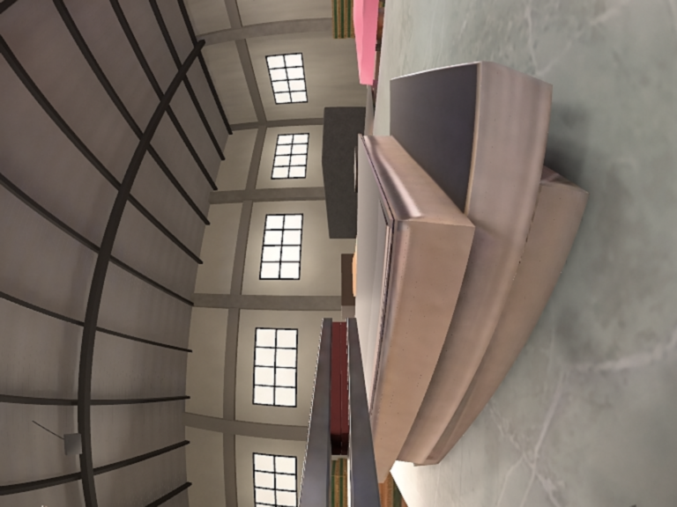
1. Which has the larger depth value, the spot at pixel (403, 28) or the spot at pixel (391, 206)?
spot at pixel (403, 28)
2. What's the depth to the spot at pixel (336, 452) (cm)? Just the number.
7.9
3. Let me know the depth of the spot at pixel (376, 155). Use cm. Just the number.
24.3
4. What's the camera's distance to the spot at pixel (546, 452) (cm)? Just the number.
12.8
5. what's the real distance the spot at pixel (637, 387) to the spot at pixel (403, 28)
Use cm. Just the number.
66.8
